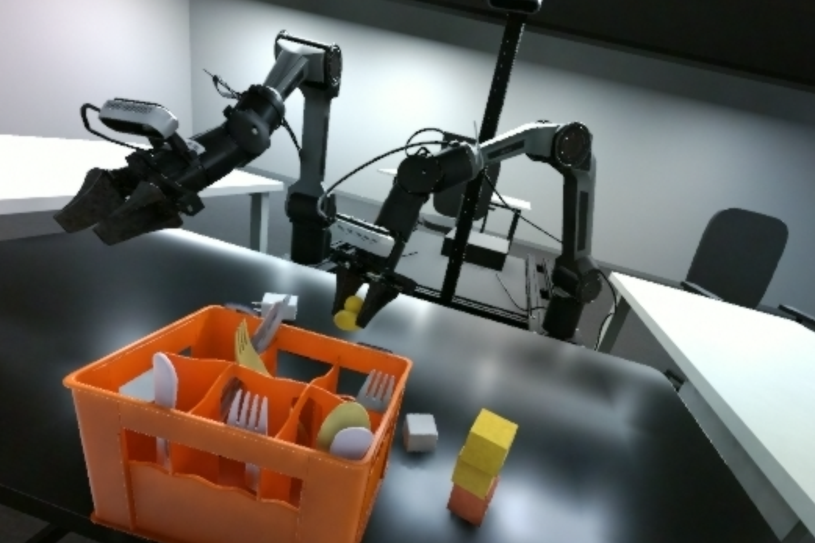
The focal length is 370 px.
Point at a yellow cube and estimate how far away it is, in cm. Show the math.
Position in the image: (495, 435)
Opposite edges: (476, 467), (501, 417)
Span in the image = sqrt((501 - 476)^2 + (467 - 417)^2) = 56 px
True span ≈ 4.7 cm
Depth = focal length * true span / span in the image = 370 * 4.7 / 56 = 31.1 cm
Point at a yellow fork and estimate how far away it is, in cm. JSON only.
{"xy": [243, 341], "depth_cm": 29.2}
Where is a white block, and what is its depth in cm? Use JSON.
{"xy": [420, 431], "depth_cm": 40.7}
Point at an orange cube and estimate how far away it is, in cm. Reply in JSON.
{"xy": [463, 499], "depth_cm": 34.6}
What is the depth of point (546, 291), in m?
1.267
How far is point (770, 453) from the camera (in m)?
0.537
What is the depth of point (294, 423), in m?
0.273
